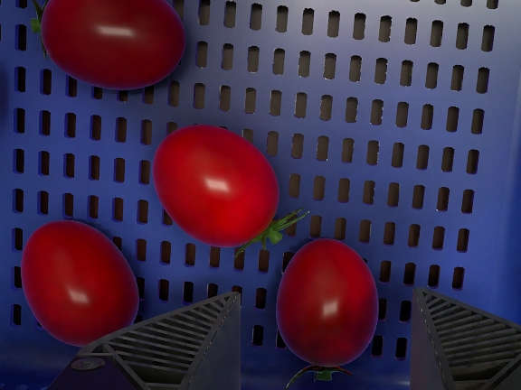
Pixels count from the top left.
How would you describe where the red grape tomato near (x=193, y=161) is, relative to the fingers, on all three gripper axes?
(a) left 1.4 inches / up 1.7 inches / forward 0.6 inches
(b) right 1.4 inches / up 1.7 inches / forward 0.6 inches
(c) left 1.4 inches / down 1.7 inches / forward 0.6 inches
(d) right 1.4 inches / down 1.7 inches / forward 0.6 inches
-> a
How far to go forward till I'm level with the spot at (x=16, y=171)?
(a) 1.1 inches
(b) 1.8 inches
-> b
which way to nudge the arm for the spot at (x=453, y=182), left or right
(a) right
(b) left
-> a
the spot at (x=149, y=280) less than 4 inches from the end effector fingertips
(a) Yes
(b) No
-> a
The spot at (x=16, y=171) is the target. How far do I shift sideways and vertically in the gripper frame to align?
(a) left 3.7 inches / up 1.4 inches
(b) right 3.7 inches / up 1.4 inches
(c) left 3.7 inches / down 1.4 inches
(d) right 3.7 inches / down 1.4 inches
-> a
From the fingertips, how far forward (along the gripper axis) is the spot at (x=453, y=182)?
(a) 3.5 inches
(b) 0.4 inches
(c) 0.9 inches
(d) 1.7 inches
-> d
